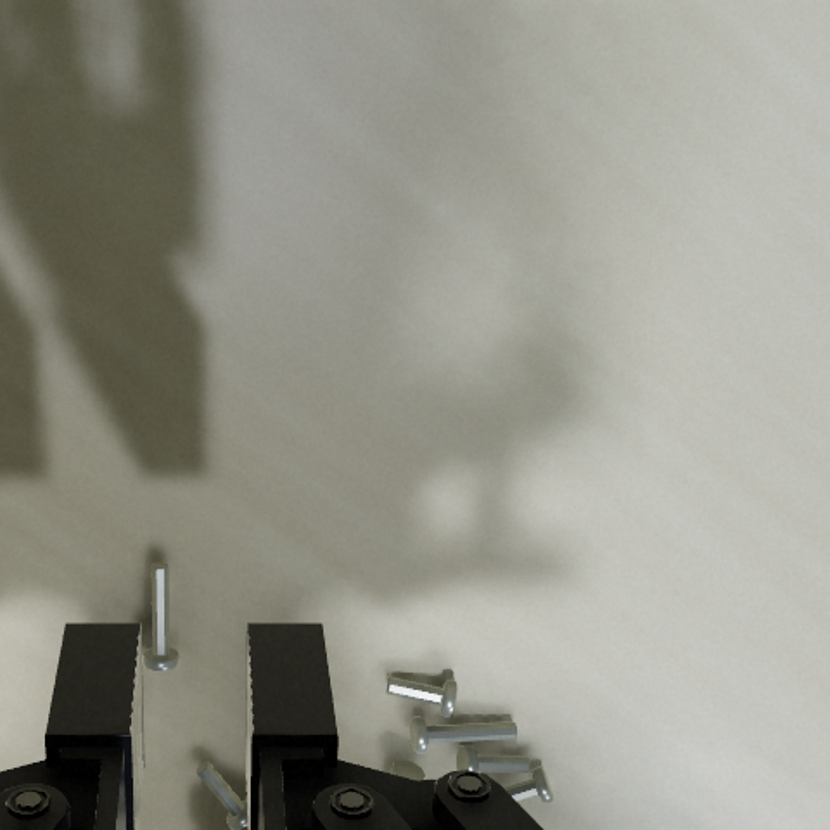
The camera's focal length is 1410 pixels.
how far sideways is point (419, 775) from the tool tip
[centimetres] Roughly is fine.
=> 3 centimetres right.
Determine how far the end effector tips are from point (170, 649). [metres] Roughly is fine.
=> 0.02 metres.
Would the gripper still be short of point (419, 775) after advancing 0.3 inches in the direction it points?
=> Yes.
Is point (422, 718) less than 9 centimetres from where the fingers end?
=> Yes.
